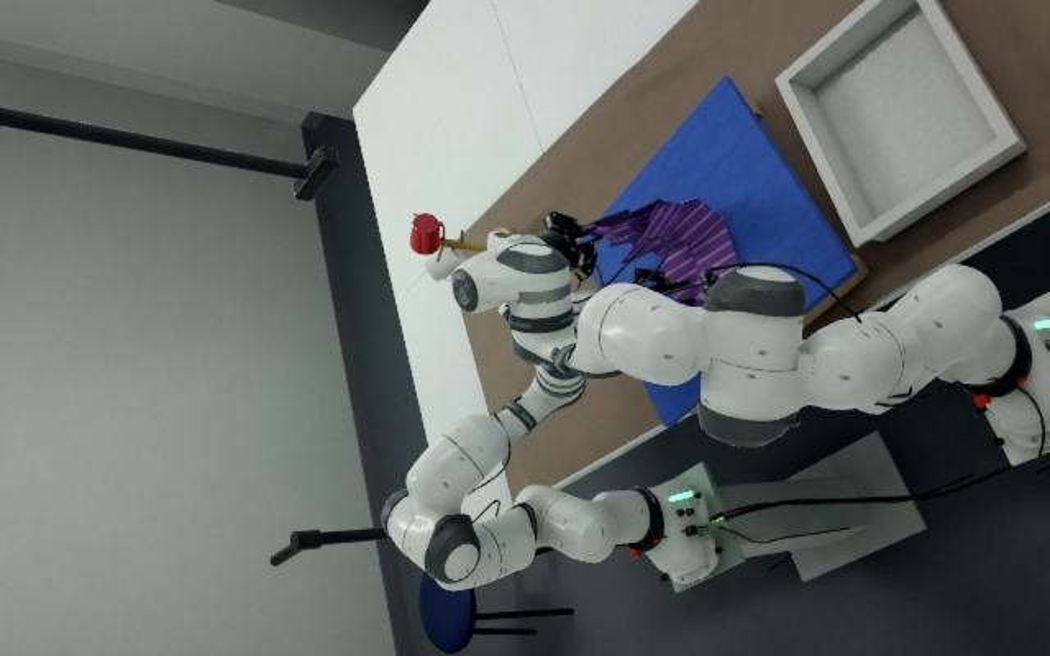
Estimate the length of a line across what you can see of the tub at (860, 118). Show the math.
Real size ≈ 36.8 cm
Edge pixels: (836, 24), (944, 203)
Apparent size = √((944 − 836)² + (203 − 24)²) = 209 px
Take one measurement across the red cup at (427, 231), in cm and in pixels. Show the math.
Real size ≈ 10.5 cm
Edge pixels: (427, 213), (427, 255)
Apparent size = 255 − 213 = 42 px
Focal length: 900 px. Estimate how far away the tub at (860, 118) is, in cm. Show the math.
Depth = focal length × real size / apparent size = 900 × 36.8 / 209 = 158.5 cm
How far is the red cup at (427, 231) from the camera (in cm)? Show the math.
Depth = focal length × real size / apparent size = 900 × 10.5 / 42 = 225.0 cm
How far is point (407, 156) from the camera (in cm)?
284.7
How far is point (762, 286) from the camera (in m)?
1.02
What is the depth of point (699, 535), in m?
1.94
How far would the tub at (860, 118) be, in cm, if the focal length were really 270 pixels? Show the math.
Depth = focal length × real size / apparent size = 270 × 36.8 / 209 = 47.5 cm
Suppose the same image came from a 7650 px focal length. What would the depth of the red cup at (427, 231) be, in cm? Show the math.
Depth = focal length × real size / apparent size = 7650 × 10.5 / 42 = 1912.5 cm
